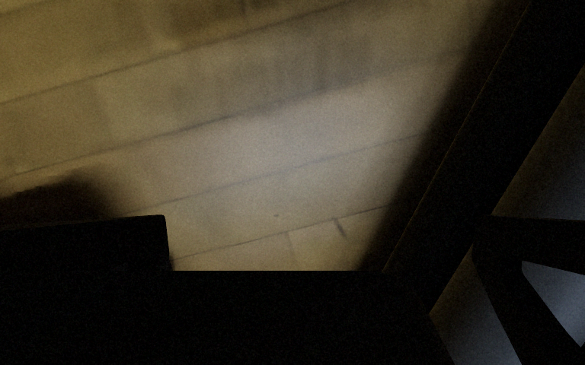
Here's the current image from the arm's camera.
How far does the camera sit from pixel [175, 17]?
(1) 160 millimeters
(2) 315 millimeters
(2) 315 millimeters
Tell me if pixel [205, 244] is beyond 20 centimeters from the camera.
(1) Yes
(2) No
(1) Yes
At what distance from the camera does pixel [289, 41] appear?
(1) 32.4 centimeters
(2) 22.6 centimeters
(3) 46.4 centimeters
(1) 32.4 centimeters
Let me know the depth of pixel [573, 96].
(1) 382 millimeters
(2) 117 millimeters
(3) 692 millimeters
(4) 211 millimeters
(4) 211 millimeters
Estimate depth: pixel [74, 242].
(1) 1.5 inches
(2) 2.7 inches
(2) 2.7 inches
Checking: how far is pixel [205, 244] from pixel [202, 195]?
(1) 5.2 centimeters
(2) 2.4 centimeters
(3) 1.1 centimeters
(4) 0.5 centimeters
(1) 5.2 centimeters
